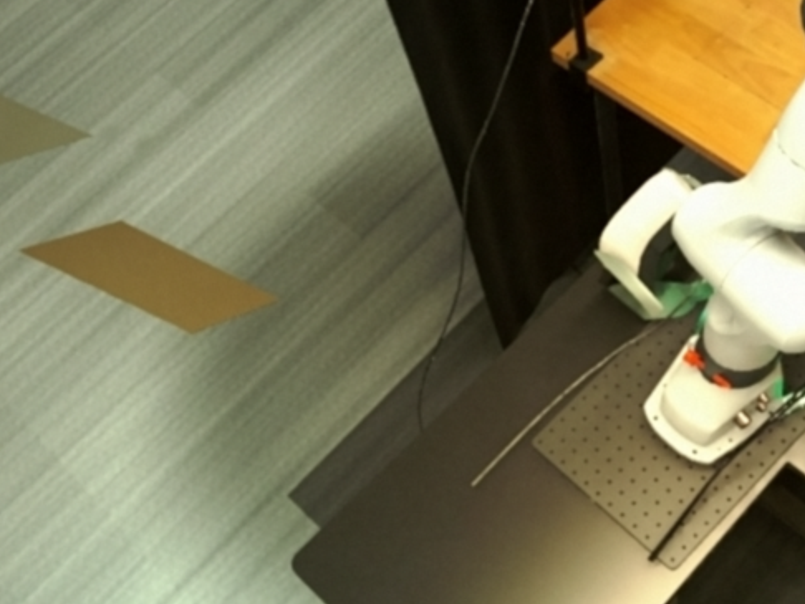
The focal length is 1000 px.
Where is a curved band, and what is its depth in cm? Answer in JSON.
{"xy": [625, 234], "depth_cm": 148.5}
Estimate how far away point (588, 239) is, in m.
2.678
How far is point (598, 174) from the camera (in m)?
2.478
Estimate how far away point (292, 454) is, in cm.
258.5
